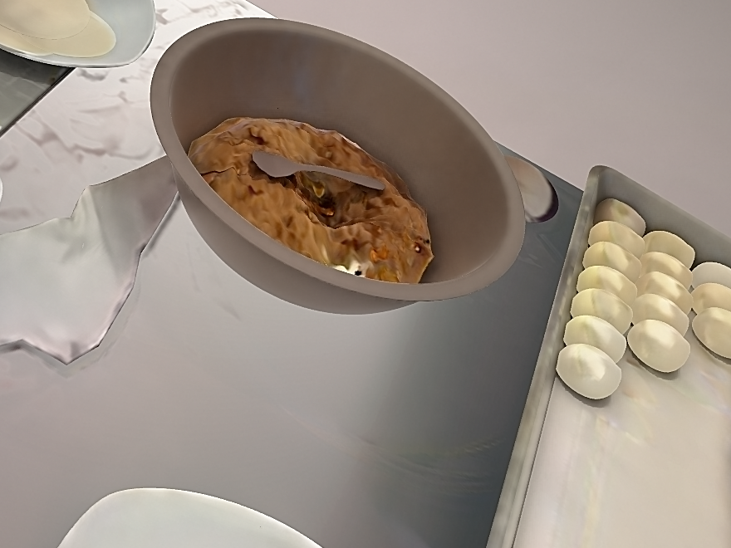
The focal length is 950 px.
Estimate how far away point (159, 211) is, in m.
0.688
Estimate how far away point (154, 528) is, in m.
0.516
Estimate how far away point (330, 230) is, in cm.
70.6
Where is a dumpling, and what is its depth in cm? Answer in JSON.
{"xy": [730, 331], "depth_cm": 79.6}
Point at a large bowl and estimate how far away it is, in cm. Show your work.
Pixel: (486, 215)
Edge pixels: (150, 84), (511, 265)
Size in pixels = sqrt((511 - 150)^2 + (265 - 84)^2) = 404 px
Real size: about 27.7 cm
Distance = focal length * real size / size in pixels = 950 * 27.7 / 404 = 65.1 cm
